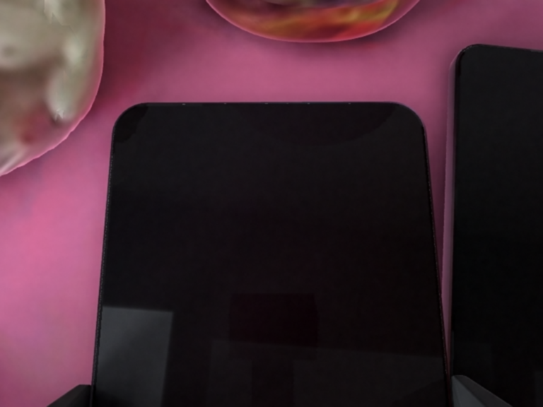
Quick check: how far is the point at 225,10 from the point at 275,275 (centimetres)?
It's about 9 centimetres.
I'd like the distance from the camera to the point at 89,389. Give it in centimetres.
10 centimetres or so.
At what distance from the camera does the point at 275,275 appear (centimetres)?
That's 11 centimetres.
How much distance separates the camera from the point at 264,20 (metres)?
0.14 metres from the camera.
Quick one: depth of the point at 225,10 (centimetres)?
15 centimetres from the camera.
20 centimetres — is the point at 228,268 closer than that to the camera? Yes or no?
yes
